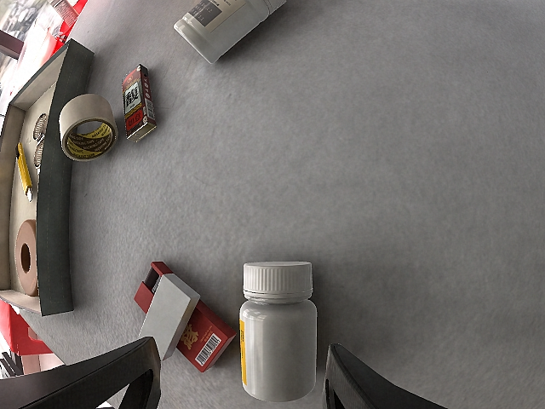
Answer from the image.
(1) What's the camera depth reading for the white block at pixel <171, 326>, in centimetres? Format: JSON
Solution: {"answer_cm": 14.1}
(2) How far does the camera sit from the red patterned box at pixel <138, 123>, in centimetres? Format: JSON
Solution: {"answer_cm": 18.6}
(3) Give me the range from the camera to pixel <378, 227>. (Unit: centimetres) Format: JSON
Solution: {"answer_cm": 13.2}
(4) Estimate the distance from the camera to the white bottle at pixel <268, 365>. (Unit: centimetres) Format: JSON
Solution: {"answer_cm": 10.5}
